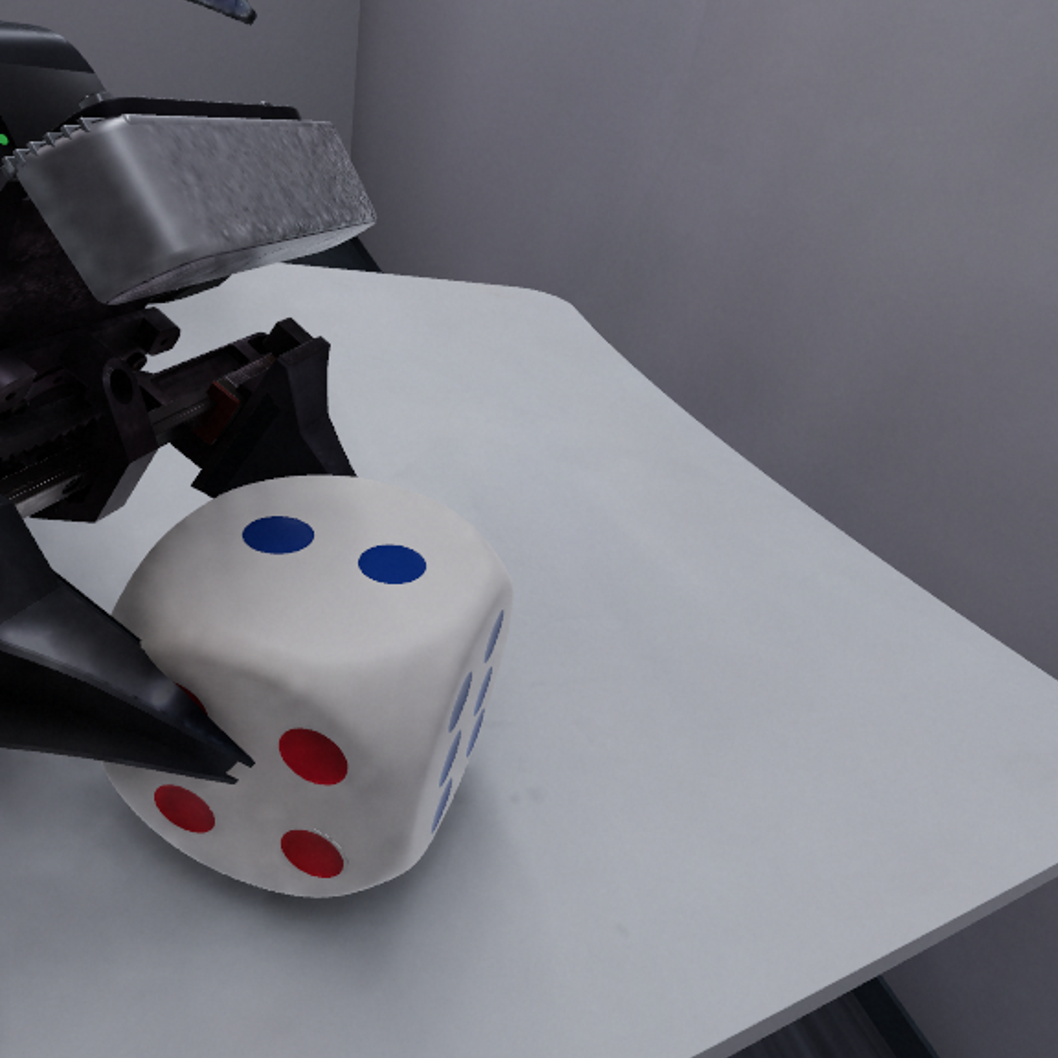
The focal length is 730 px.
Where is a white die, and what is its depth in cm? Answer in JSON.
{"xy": [370, 641], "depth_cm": 15.8}
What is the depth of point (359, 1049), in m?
0.176
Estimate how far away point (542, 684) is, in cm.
29.6
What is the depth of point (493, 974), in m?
0.198
